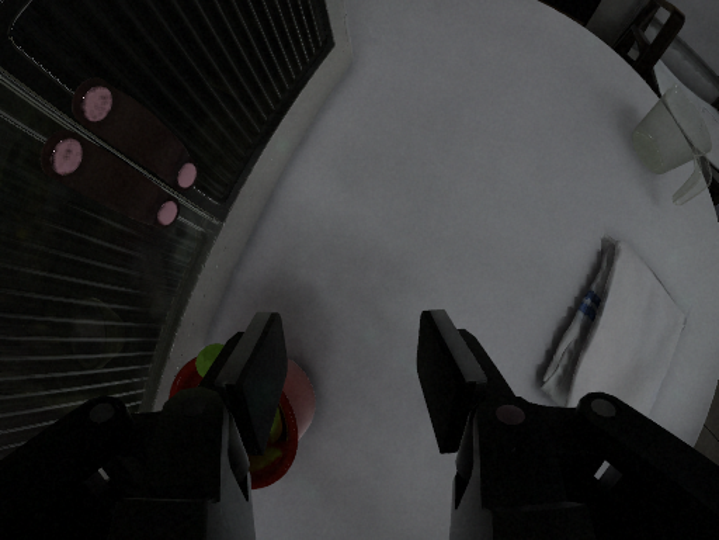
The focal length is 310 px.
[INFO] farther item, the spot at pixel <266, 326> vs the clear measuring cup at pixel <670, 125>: the clear measuring cup at pixel <670, 125>
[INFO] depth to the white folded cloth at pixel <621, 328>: 20.0 centimeters
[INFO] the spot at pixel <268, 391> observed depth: 6.9 centimeters
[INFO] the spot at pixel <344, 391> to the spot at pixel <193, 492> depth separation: 20.7 centimeters
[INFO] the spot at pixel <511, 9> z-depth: 29.4 centimeters
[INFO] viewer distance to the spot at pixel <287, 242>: 25.9 centimeters
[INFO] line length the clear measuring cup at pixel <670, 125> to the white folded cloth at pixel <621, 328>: 21.5 centimeters
